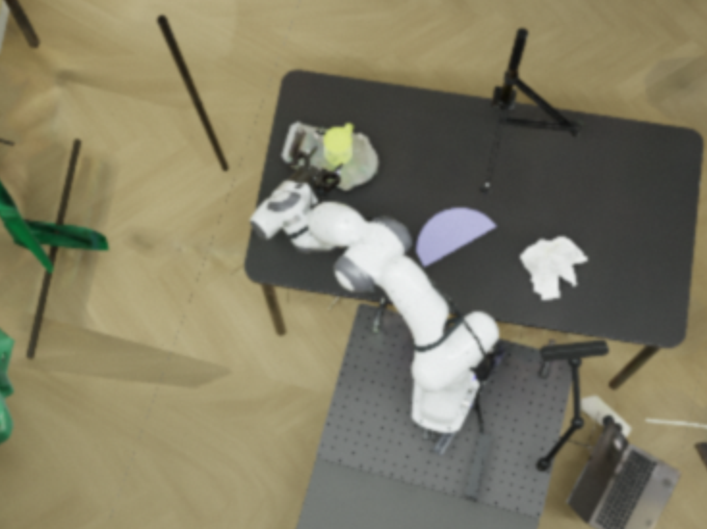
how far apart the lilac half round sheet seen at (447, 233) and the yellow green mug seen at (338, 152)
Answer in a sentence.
The lilac half round sheet seen at (447, 233) and the yellow green mug seen at (338, 152) sit about 0.41 m from each other.
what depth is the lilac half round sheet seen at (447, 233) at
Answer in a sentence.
The camera is separated from the lilac half round sheet seen at (447, 233) by 3.48 m.
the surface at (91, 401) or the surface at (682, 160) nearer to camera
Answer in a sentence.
Checking the surface at (91, 401) against the surface at (682, 160), the one with less depth is the surface at (682, 160).
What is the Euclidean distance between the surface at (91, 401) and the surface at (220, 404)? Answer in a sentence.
A straight line from the surface at (91, 401) to the surface at (220, 404) would be 0.45 m long.
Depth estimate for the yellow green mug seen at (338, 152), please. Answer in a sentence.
The depth of the yellow green mug seen at (338, 152) is 3.44 m.
